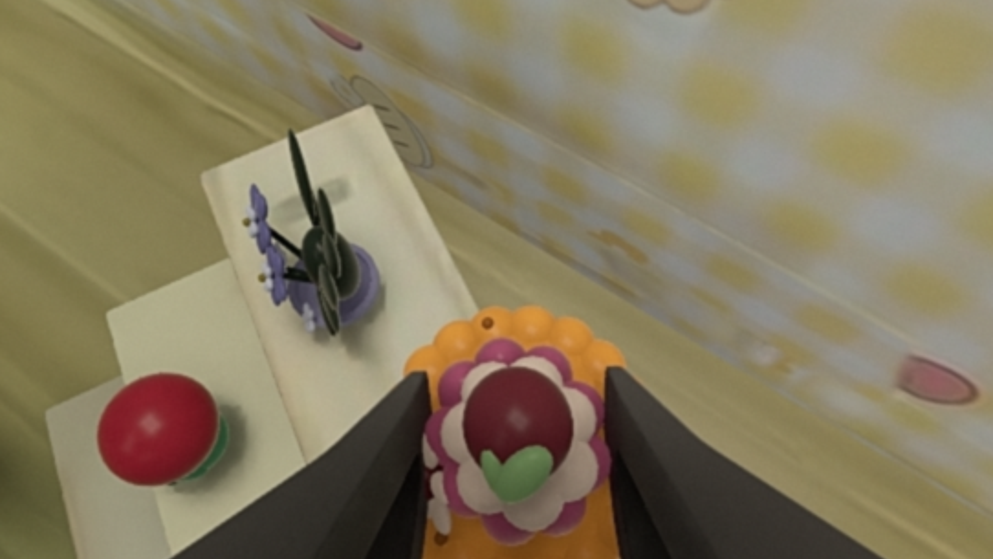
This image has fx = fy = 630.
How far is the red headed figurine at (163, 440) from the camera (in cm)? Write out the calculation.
Actual span ≈ 3.6 cm
Opposite edges: (134, 381), (184, 481)
Apparent span = √((184 − 134)² + (481 − 381)²) = 112 px
Depth = focal length × actual span ÷ apparent span = 630 × 3.6 ÷ 112 = 20.2 cm
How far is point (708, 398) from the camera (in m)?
0.352
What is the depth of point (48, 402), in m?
0.349
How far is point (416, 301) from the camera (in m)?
0.199
